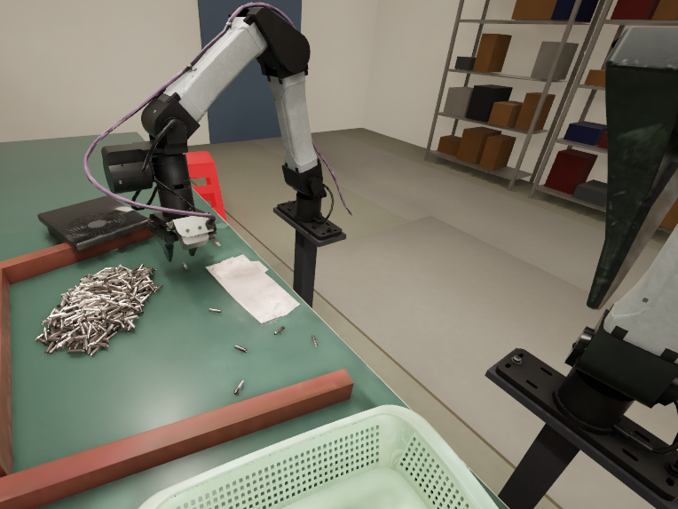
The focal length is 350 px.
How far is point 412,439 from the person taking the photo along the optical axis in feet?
1.248

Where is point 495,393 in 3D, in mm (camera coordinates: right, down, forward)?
(595, 537, 1440)

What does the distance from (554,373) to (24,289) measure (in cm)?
86.6

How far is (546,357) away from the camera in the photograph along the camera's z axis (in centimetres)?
164.2

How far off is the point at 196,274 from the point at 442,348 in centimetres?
124.6

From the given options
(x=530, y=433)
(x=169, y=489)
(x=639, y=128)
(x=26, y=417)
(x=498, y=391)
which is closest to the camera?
(x=639, y=128)

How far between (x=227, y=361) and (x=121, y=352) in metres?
0.158

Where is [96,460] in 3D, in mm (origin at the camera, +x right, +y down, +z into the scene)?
(-247, 208, 341)

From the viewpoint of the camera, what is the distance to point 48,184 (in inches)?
37.50

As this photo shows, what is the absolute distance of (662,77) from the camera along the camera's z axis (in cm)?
10.8

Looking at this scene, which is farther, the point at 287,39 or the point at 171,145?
the point at 287,39

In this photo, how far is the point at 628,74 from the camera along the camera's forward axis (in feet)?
0.372

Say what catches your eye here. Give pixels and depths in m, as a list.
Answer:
- flat whitish sheet (265,291): 0.647 m
- black rectangular slab (67,222): 0.683 m

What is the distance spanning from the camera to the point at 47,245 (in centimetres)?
69.7

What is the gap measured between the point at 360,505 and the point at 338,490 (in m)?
0.026

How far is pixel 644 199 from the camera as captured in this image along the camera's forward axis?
142mm

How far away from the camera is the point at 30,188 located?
917 millimetres
